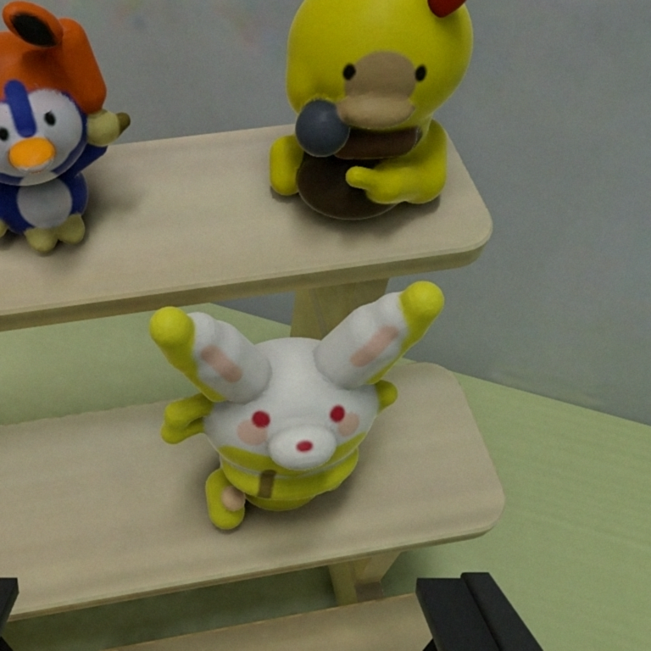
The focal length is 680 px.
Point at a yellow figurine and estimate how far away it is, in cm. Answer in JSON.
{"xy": [364, 156], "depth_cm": 14.9}
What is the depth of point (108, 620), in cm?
25.3
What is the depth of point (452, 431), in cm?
18.9
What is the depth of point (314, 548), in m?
0.171
